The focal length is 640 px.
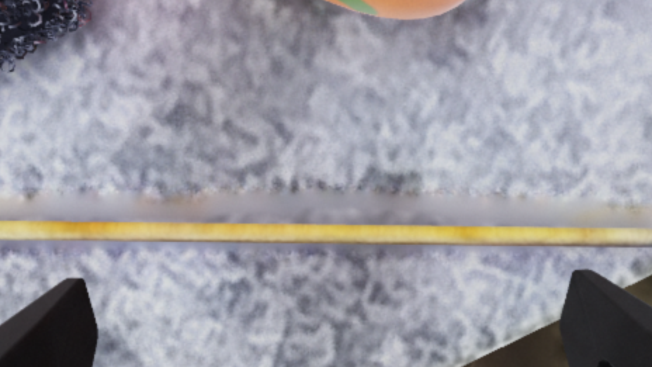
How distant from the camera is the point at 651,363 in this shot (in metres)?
0.087

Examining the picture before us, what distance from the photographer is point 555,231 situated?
0.196 m

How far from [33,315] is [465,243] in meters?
0.133

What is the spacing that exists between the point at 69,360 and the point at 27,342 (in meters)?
0.016

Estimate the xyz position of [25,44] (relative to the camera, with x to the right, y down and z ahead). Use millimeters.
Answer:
(-84, -39, 174)

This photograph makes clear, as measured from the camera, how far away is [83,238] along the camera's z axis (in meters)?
0.192

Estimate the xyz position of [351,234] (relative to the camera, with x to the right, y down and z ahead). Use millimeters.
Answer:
(8, 15, 194)

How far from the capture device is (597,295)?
10.1cm

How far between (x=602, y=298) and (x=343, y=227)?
102mm

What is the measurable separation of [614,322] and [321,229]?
107 mm

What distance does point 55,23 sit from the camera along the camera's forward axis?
178mm

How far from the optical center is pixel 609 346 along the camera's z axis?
9.8 cm

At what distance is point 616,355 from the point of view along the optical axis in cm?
9.6

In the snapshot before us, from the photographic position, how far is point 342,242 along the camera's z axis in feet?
0.639

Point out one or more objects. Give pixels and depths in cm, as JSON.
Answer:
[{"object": "thin yellow-tan stick", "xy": [148, 228], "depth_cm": 19.2}]
